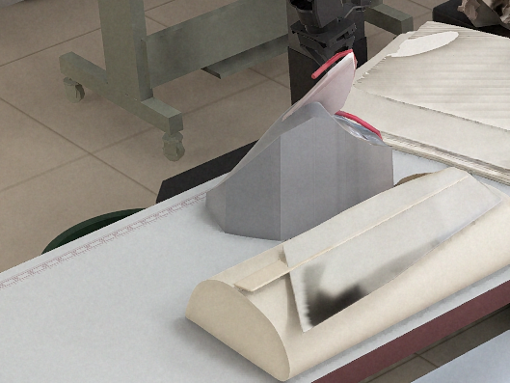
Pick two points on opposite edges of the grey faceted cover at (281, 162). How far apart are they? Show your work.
Actual size ≈ 28.3 cm
Endpoints: (205, 201), (364, 121)
Apparent size = √((364 − 205)² + (201 − 121)²) = 178 px
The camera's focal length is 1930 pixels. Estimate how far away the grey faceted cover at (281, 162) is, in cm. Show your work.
Depth = focal length × actual size ÷ apparent size = 1930 × 28.3 ÷ 178 = 306.8 cm
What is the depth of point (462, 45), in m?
3.46
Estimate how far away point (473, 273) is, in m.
2.79
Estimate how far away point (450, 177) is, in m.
2.86
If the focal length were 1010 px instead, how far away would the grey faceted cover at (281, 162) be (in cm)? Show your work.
Depth = focal length × actual size ÷ apparent size = 1010 × 28.3 ÷ 178 = 160.6 cm
